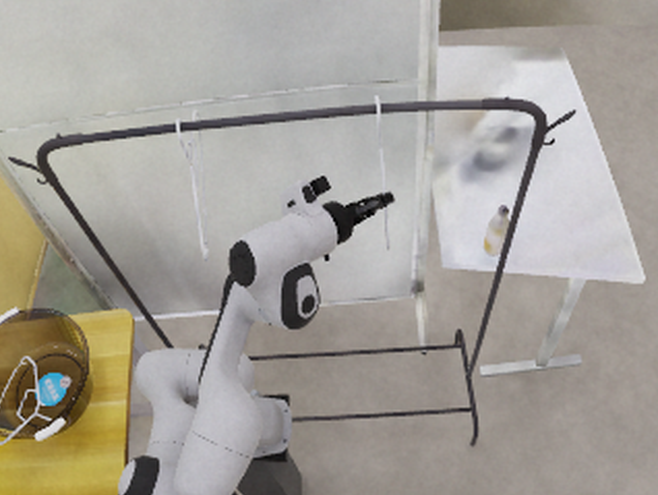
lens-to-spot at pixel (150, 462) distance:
1.06 meters
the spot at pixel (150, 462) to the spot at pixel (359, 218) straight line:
0.55 meters
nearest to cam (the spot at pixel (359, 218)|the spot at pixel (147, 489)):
The spot at pixel (147, 489)
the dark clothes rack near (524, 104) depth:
1.20 meters
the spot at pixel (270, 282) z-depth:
1.04 meters
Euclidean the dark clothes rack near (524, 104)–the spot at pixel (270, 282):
0.57 meters
